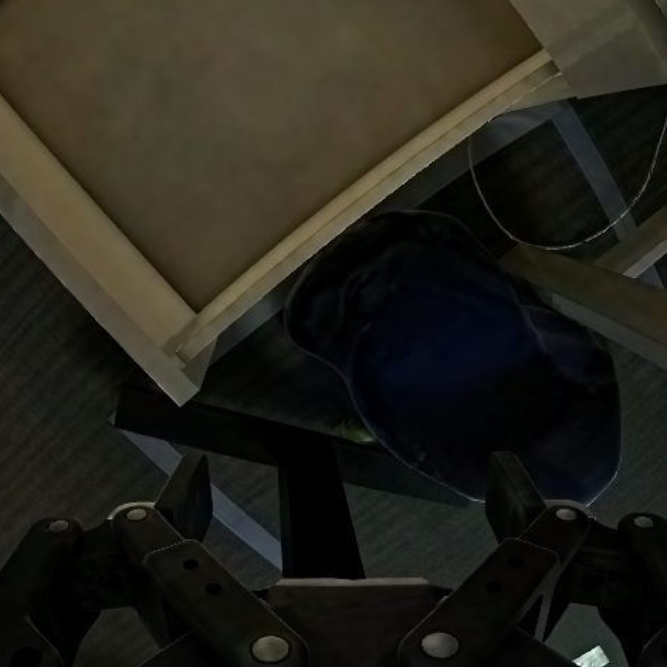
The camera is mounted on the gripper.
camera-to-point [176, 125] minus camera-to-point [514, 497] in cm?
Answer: ~28.2 centimetres
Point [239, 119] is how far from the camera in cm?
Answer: ~42.0 centimetres
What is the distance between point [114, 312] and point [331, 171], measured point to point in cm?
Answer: ~20.7 centimetres
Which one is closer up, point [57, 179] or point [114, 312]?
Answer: point [114, 312]
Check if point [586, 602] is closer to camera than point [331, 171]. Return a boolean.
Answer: true
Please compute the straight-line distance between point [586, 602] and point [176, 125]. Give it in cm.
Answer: ~42.3 centimetres
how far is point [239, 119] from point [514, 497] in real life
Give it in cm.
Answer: ~37.5 centimetres
